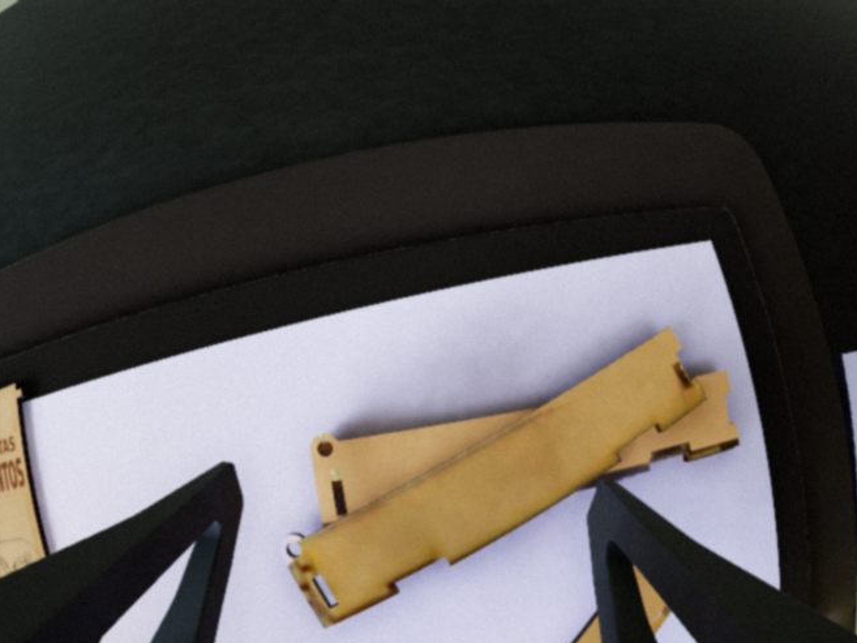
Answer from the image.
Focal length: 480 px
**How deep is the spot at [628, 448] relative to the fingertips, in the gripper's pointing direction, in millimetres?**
23mm in the pointing direction.

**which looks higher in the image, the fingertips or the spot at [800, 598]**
In the image, the fingertips appear higher than the spot at [800, 598].

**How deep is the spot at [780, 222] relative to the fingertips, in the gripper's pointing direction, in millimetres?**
101mm in the pointing direction.

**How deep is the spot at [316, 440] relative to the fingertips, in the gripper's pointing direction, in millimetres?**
21mm in the pointing direction.

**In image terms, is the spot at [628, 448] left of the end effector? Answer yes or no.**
No.

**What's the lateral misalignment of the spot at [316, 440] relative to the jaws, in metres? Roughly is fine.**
Close to 0.03m to the left.

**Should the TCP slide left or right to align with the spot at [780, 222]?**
right

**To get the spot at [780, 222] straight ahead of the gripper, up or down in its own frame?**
Move up.

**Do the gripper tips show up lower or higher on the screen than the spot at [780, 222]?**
The gripper tips are lower in the picture.

